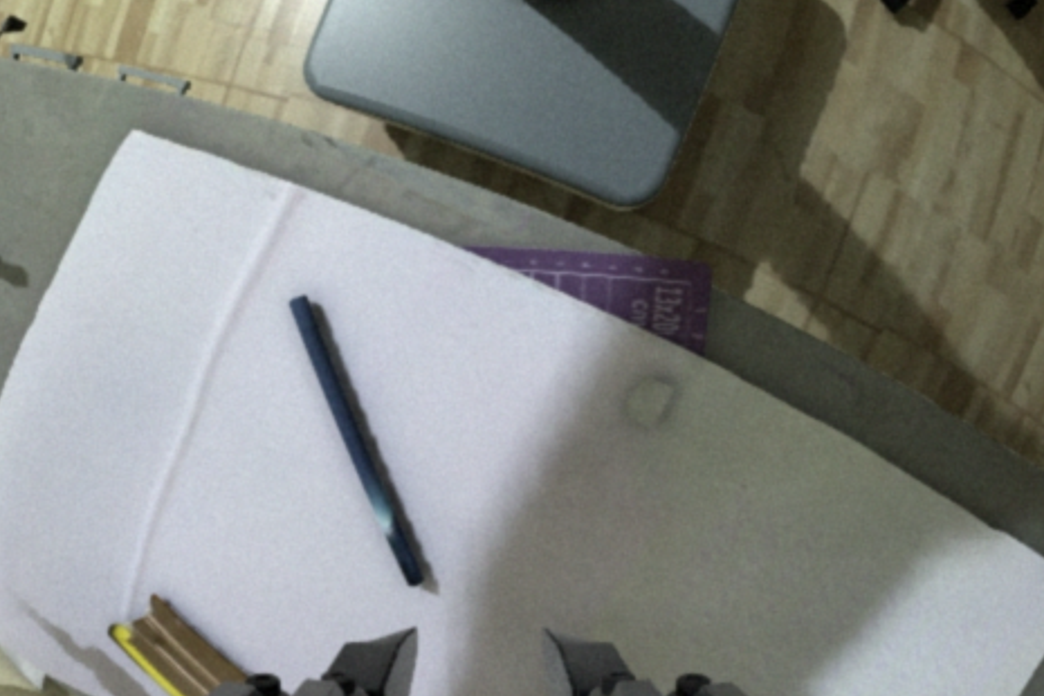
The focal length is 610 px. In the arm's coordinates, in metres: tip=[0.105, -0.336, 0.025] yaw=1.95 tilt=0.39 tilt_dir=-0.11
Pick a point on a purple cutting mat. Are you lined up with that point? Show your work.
Purple cutting mat: pixel (647, 279)
Spot straight below the gripper: (526, 487)
Gap right in the picture ~ 0.046 m
Gap up in the picture ~ 0.090 m
Picture right, in the arm's axes = (cos(yaw), sin(yaw)) = (cos(1.95), sin(1.95)) = (-0.370, 0.929)
Picture up, in the arm's axes = (-sin(yaw), cos(yaw)) = (-0.929, -0.370)
Move = gap right * picture right + gap up * picture up = 0.046 * (-0.370, 0.929) + 0.090 * (-0.929, -0.370) = (-0.101, 0.009) m
New position = tip + move = (0.105, -0.336) + (-0.101, 0.009) = (0.004, -0.327) m
Distance to move = sqrt((-0.101)**2 + 0.009**2) = 0.101 m
Lined up (within 0.02 m)? 0.101 >= 0.02, so no
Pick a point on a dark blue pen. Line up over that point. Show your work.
Dark blue pen: pixel (322, 360)
Spot straight below the gripper: (526, 487)
Gap right in the picture ~ -0.086 m
Gap up in the picture ~ 0.055 m
Picture right, in the arm's axes = (cos(yaw), sin(yaw)) = (cos(1.95), sin(1.95)) = (-0.370, 0.929)
Picture up, in the arm's axes = (-sin(yaw), cos(yaw)) = (-0.929, -0.370)
Move = gap right * picture right + gap up * picture up = -0.086 * (-0.370, 0.929) + 0.055 * (-0.929, -0.370) = (-0.019, -0.100) m
New position = tip + move = (0.105, -0.336) + (-0.019, -0.100) = (0.086, -0.436) m
Distance to move = sqrt((-0.019)**2 + (-0.100)**2) = 0.102 m
Lined up before the move (within 0.02 m)? 0.102 >= 0.02, so no
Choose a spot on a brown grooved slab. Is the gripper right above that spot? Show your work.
Brown grooved slab: pixel (158, 643)
Spot straight below the gripper: (526, 487)
Gap right in the picture ~ -0.229 m
Gap up in the picture ~ -0.134 m
Picture right, in the arm's axes = (cos(yaw), sin(yaw)) = (cos(1.95), sin(1.95)) = (-0.370, 0.929)
Picture up, in the arm's axes = (-sin(yaw), cos(yaw)) = (-0.929, -0.370)
Move = gap right * picture right + gap up * picture up = -0.229 * (-0.370, 0.929) + (-0.134) * (-0.929, -0.370) = (0.209, -0.163) m
New position = tip + move = (0.105, -0.336) + (0.209, -0.163) = (0.314, -0.499) m
Distance to move = sqrt(0.209**2 + (-0.163)**2) = 0.265 m
Lined up (within 0.02 m)? 0.265 >= 0.02, so no
